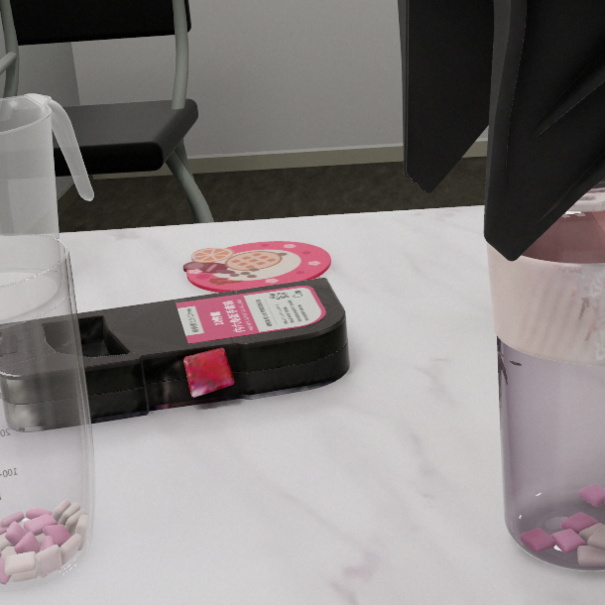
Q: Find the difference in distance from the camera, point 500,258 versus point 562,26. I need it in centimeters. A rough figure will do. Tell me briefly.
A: That's about 21 cm.
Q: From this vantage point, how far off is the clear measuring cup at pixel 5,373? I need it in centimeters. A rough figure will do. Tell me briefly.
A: 56 cm from the camera.
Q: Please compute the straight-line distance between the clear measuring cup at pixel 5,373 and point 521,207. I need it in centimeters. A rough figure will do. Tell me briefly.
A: Around 29 cm.
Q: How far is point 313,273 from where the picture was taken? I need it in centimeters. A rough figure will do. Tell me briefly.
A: Estimated at 98 cm.
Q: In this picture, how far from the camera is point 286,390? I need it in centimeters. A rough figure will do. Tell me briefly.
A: Point 286,390 sits about 79 cm away.
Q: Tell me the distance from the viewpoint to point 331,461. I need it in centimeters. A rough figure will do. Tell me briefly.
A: Maybe 70 cm.
